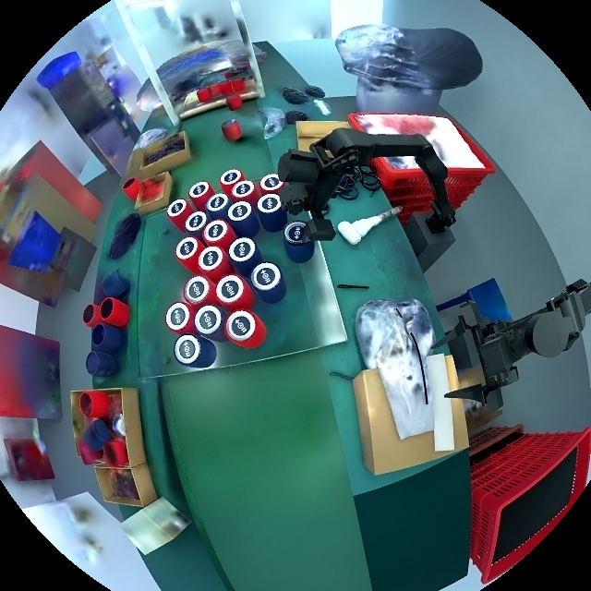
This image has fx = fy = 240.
(1) Is the brown cardboard box seen at (367, 383) in front of the blue cylinder seen at (107, 364), as seen from the camera? Return a boolean.
Solution: true
(2) Is the surface at (319, 551) in front of the surface at (305, 88), as seen from the camera? Return a boolean.
Solution: true
(3) Is the surface at (188, 180) in front of the surface at (184, 261), as seen from the camera? Return a boolean.
Solution: false
(4) Is the surface at (316, 106) in front of the surface at (283, 407), as seen from the camera? Return a boolean.
Solution: false
